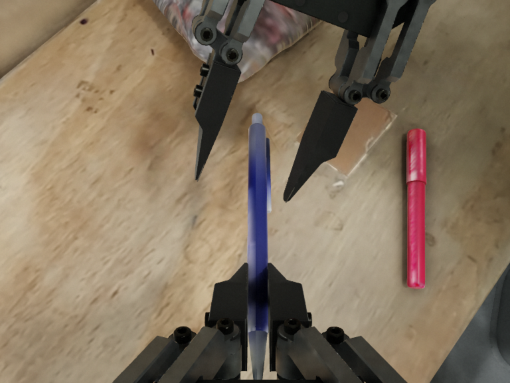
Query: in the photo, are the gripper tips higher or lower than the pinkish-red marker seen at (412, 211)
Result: lower
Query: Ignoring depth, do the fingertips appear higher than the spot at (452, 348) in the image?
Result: yes
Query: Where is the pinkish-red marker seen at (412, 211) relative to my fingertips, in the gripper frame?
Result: right by 0.128 m, down by 0.032 m, forward by 0.159 m
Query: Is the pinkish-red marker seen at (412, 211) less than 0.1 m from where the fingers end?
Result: no
